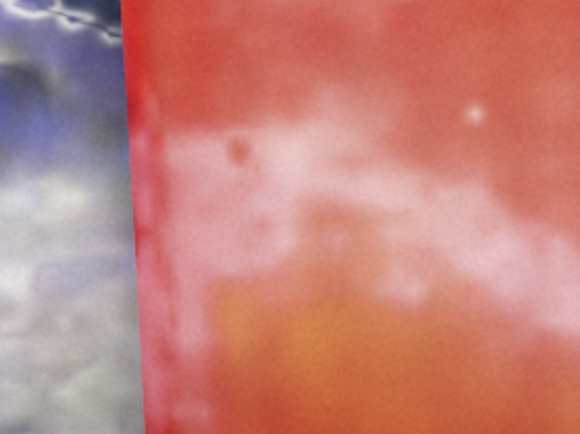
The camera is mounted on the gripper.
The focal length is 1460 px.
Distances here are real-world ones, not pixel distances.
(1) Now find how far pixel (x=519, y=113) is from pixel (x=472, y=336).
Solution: 2.1 cm
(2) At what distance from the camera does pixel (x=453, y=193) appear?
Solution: 13.6 cm
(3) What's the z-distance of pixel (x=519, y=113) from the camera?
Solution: 13.6 cm
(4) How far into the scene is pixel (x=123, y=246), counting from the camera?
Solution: 14.6 cm
